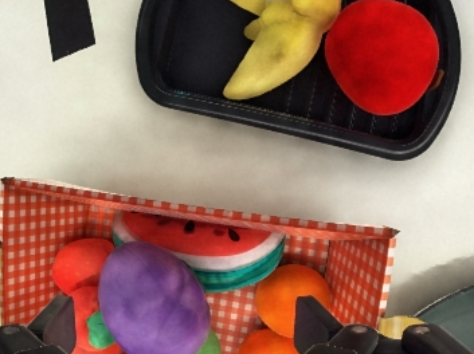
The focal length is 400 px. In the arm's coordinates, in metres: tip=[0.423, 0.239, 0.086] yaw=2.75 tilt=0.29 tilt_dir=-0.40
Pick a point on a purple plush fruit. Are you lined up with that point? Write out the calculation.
Purple plush fruit: at (151, 319)
Spot straight below the gripper: (231, 252)
Error right in the image ~ -0.035 m
Error up in the image ~ -0.028 m
Image right, in the arm's axes = (cos(yaw), sin(yaw)) = (cos(2.75), sin(2.75)) = (-0.924, 0.382)
Image up, in the arm's axes = (-sin(yaw), cos(yaw)) = (-0.382, -0.924)
Move = error right * image right + error up * image up = -0.035 * (-0.924, 0.382) + (-0.028) * (-0.382, -0.924) = (0.043, 0.013) m
New position = tip + move = (0.423, 0.239) + (0.043, 0.013) = (0.466, 0.252) m
Distance to move = sqrt(0.043**2 + 0.013**2) = 0.045 m
Lined up (within 0.02 m)? 0.045 >= 0.02, so no
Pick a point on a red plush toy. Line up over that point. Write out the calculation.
Red plush toy: at (380, 65)
Spot straight below the gripper: (231, 252)
Error right in the image ~ 0.097 m
Error up in the image ~ 0.120 m
Image right, in the arm's axes = (cos(yaw), sin(yaw)) = (cos(2.75), sin(2.75)) = (-0.924, 0.382)
Image up, in the arm's axes = (-sin(yaw), cos(yaw)) = (-0.382, -0.924)
Move = error right * image right + error up * image up = 0.097 * (-0.924, 0.382) + 0.120 * (-0.382, -0.924) = (-0.135, -0.074) m
New position = tip + move = (0.423, 0.239) + (-0.135, -0.074) = (0.288, 0.165) m
Distance to move = sqrt((-0.135)**2 + (-0.074)**2) = 0.154 m
Lined up before the move (within 0.02 m)? 0.154 >= 0.02, so no
